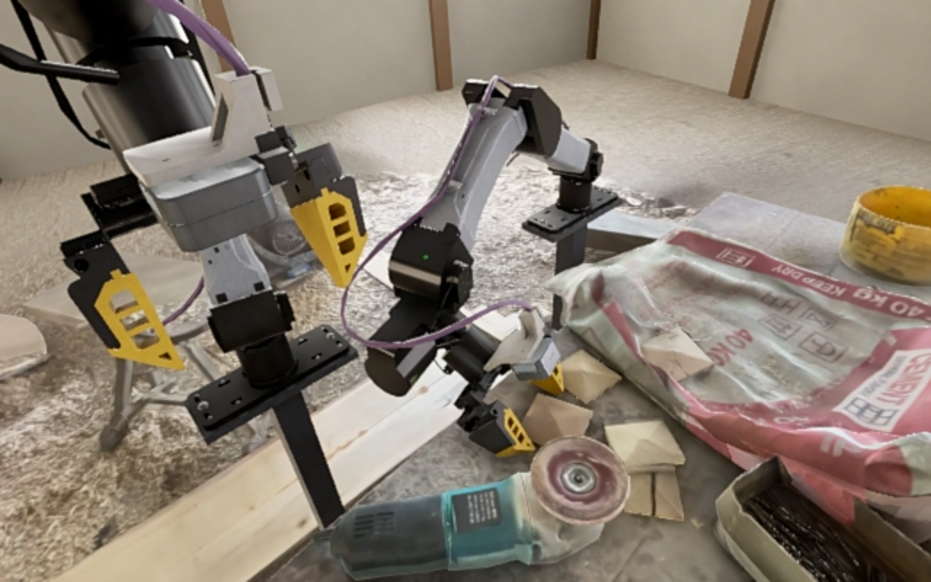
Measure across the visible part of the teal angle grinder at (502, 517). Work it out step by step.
Physical size ≈ 25.9 cm
Edge pixels: (347, 571), (628, 475)
Apparent size = sqrt((628 - 347)^2 + (571 - 475)^2) = 297 px
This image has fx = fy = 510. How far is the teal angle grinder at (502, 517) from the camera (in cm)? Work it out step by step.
Depth = focal length * physical size / apparent size = 510 * 25.9 / 297 = 44.5 cm
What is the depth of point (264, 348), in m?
0.609
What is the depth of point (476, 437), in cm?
56.1
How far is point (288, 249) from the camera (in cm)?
213.6
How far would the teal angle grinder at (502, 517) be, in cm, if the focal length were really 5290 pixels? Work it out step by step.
Depth = focal length * physical size / apparent size = 5290 * 25.9 / 297 = 461.3 cm
